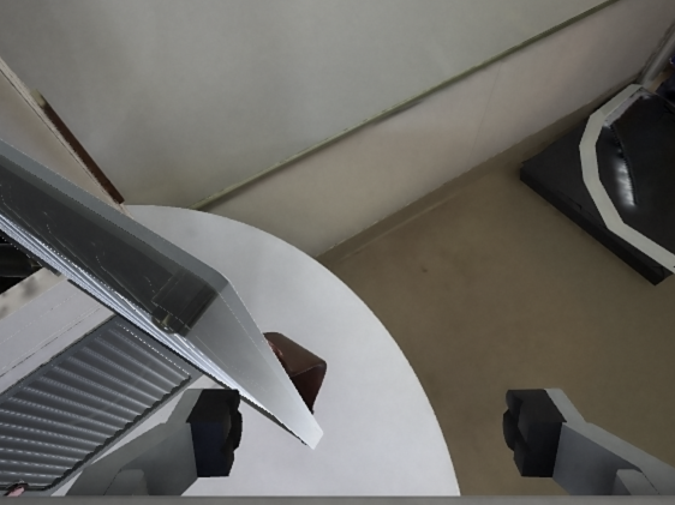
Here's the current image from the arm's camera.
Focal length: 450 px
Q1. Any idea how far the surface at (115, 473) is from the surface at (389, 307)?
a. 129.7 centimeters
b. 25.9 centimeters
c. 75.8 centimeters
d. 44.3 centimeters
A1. a.

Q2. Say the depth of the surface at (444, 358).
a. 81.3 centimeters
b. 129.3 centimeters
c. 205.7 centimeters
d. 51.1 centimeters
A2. b.

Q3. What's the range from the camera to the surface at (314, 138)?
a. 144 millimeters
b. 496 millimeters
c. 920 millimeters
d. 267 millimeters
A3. c.

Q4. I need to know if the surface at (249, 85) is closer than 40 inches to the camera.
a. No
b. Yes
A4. b.

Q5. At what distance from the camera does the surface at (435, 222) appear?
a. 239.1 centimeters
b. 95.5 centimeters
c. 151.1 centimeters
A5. c.

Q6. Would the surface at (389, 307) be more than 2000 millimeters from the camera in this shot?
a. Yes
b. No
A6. b.

